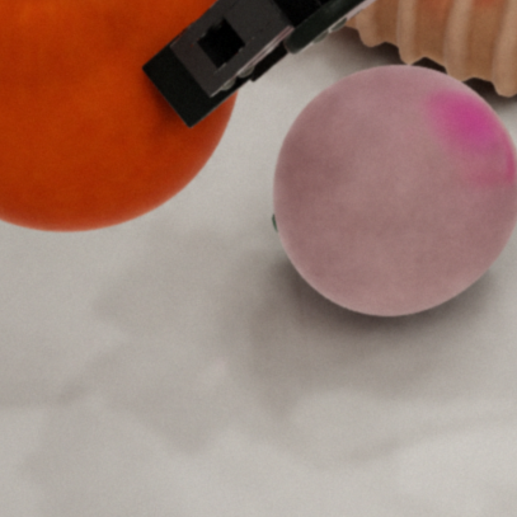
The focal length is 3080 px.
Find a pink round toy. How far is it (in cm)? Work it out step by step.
Pixel: (393, 194)
Edges: (304, 280), (484, 100)
Size in the image = √((484 - 304)² + (280 - 100)²) = 255 px
Real size ≈ 6.6 cm
Depth = focal length × real size / size in the image = 3080 × 6.6 / 255 = 79.7 cm
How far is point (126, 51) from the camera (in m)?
0.710
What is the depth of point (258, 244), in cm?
84.0
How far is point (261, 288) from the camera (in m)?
0.830
